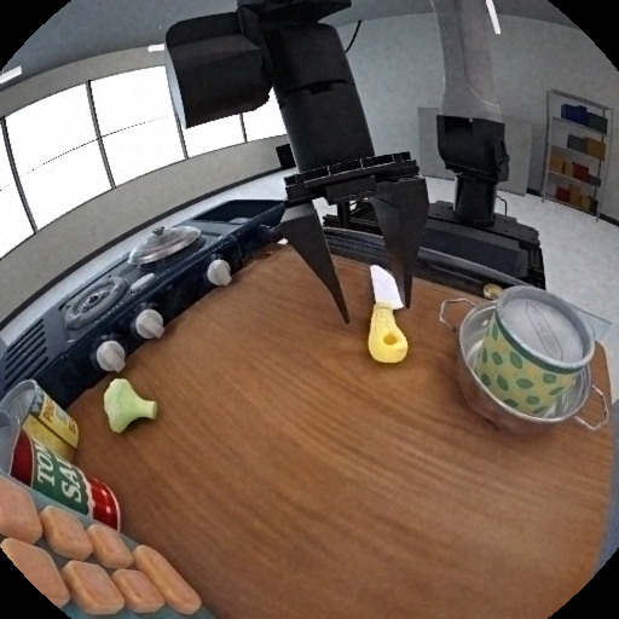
Give the 3D distance separating the silver pot lid at (151, 252) and pixel (80, 324).
(a) 18.4 centimetres
(b) 10.6 centimetres

b

The yellow handled toy knife at (392, 339) and pixel (368, 446): which is further from the camera?
(a) pixel (368, 446)
(b) the yellow handled toy knife at (392, 339)

b

Work out which of the stove knob at (149, 328) and the silver pot lid at (151, 252) is closer to the camera.
(a) the silver pot lid
(b) the stove knob

b

How far away does the green broccoli at (120, 400) sit from the point where this was shot?
(a) 26.5 centimetres
(b) 14.1 centimetres
(c) 49.8 centimetres
(d) 7.5 centimetres

b

Along the viewing direction, how far away is pixel (283, 254)?
(a) 32.3 centimetres
(b) 63.1 centimetres

a

